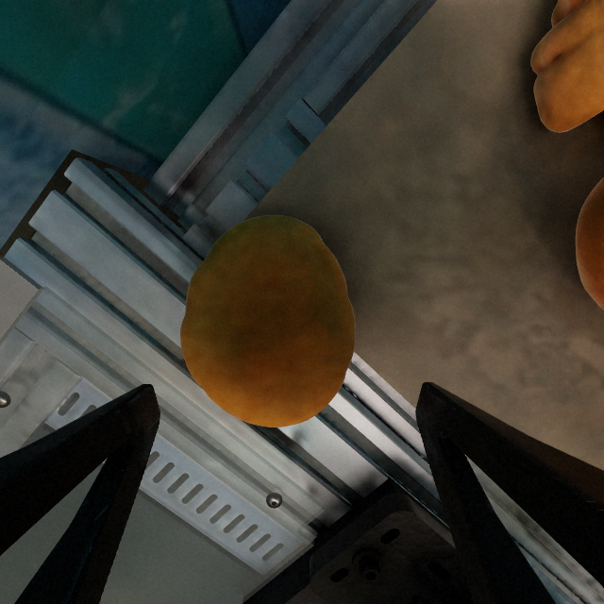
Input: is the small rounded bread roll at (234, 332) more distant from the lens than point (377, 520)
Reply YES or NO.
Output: NO
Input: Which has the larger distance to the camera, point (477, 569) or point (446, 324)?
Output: point (446, 324)
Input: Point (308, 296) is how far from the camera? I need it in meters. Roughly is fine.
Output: about 0.10m
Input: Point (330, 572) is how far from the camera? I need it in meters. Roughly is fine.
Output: about 0.14m
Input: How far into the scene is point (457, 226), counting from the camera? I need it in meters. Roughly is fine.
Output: about 0.13m
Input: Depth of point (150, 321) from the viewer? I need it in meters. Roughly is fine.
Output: about 0.14m
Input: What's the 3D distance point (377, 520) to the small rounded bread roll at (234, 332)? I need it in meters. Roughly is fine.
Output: about 0.12m
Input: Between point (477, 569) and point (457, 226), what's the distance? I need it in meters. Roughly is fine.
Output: about 0.12m
